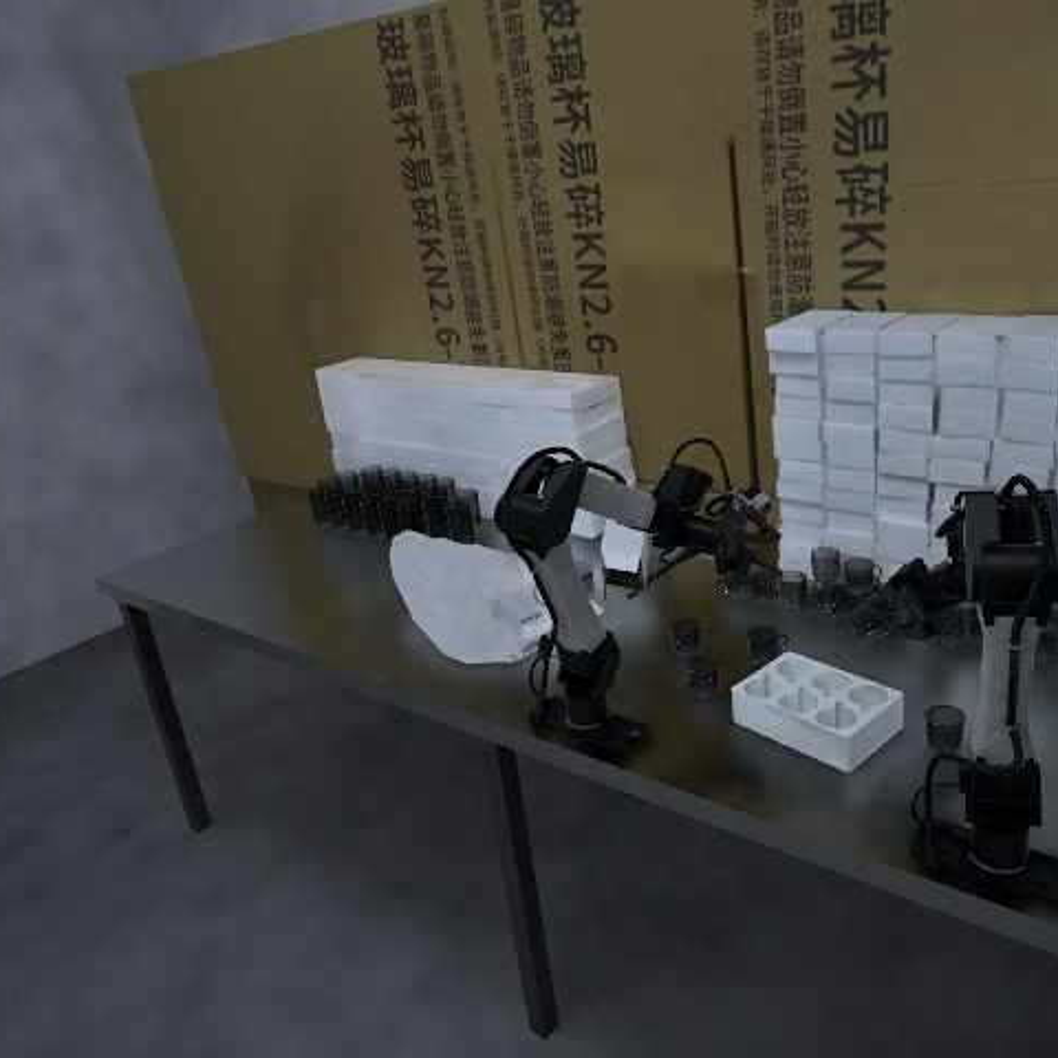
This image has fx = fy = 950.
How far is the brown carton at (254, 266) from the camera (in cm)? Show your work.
Physical size ≈ 106.4 cm
Opposite edges: (204, 57), (293, 429)
Size in the image = √((293 − 204)² + (429 − 57)²) = 382 px
Depth = focal length × physical size / size in the image = 950 × 106.4 / 382 = 264.6 cm
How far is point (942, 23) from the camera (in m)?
1.522
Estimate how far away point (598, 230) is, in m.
2.061
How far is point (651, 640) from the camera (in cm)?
172.2
